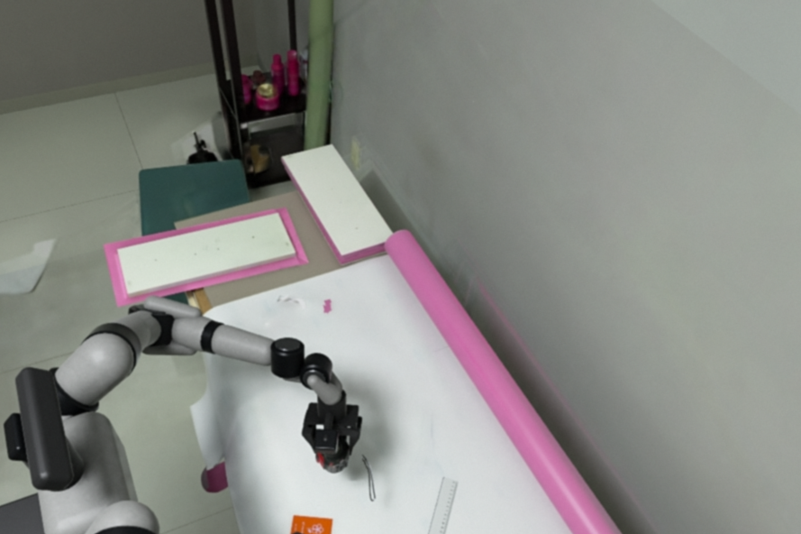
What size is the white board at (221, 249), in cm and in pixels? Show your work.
Physical size ≈ 52.2 cm
Edge pixels: (110, 275), (296, 232)
Size in pixels = sqrt((296 - 110)^2 + (275 - 232)^2) = 191 px
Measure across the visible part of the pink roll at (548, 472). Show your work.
Physical size ≈ 8.6 cm
Edge pixels: (537, 481), (569, 458)
Size in pixels = sqrt((569 - 537)^2 + (481 - 458)^2) = 39 px
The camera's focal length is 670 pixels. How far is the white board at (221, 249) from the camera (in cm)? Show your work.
Depth = focal length * physical size / size in pixels = 670 * 52.2 / 191 = 183.1 cm
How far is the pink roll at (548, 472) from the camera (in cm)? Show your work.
Depth = focal length * physical size / size in pixels = 670 * 8.6 / 39 = 147.7 cm
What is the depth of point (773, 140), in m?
1.08
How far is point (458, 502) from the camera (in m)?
1.47
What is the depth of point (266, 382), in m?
1.63
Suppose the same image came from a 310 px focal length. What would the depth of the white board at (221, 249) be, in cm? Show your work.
Depth = focal length * physical size / size in pixels = 310 * 52.2 / 191 = 84.7 cm
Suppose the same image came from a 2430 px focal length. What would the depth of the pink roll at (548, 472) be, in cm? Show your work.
Depth = focal length * physical size / size in pixels = 2430 * 8.6 / 39 = 535.8 cm
